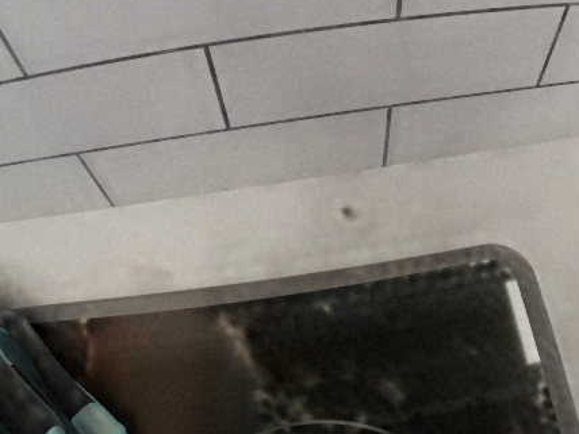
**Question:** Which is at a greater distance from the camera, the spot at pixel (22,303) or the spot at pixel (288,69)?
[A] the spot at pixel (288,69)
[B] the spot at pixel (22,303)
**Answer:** B

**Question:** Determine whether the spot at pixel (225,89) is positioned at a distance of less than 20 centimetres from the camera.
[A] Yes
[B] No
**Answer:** A

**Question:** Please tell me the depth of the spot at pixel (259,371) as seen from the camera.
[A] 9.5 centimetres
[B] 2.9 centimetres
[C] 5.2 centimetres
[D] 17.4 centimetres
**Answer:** D

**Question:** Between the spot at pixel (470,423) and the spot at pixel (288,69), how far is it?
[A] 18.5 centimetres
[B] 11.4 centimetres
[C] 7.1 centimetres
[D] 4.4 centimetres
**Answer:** B

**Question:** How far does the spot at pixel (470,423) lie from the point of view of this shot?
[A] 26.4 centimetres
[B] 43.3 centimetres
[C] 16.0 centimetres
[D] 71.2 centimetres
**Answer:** C

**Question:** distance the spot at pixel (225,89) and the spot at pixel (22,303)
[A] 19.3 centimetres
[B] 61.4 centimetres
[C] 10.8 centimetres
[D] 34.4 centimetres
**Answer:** C

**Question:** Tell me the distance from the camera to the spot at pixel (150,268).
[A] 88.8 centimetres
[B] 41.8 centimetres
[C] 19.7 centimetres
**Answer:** C

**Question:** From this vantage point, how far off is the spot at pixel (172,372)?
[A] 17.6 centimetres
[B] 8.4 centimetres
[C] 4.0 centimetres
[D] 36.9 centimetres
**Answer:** A

